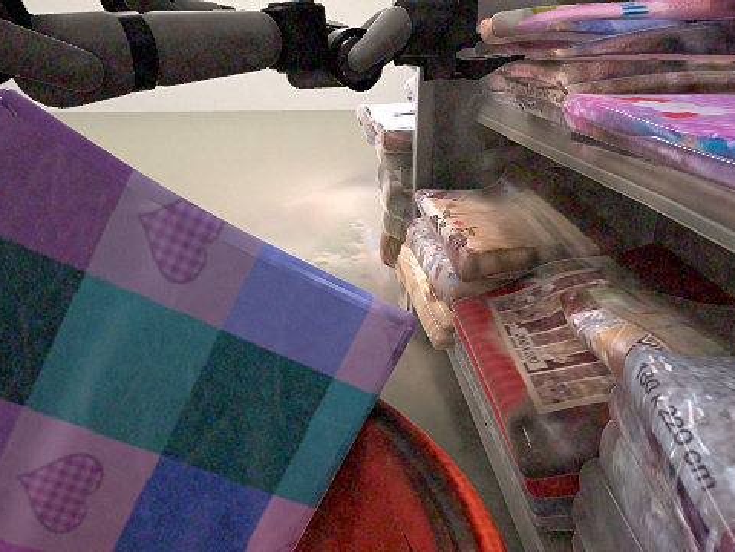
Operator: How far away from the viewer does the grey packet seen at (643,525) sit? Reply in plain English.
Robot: The photo places the grey packet seen at (643,525) at a depth of 39.2 centimetres.
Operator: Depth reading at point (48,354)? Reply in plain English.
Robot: From the viewpoint of this photo, point (48,354) is 32.6 centimetres away.
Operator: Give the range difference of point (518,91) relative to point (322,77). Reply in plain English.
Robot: Measured from the camera, point (518,91) sits behind point (322,77) by 21.0 centimetres.
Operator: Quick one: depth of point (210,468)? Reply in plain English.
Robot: The distance between the lens and point (210,468) is 35.4 centimetres.
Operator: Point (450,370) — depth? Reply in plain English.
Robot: The depth of point (450,370) is 105.7 centimetres.
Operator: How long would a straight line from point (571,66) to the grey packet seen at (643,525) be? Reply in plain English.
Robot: The vector from point (571,66) to the grey packet seen at (643,525) has a length of 48.1 centimetres.
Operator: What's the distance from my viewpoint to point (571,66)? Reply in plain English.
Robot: The camera's distance to point (571,66) comes out to 66.9 centimetres.
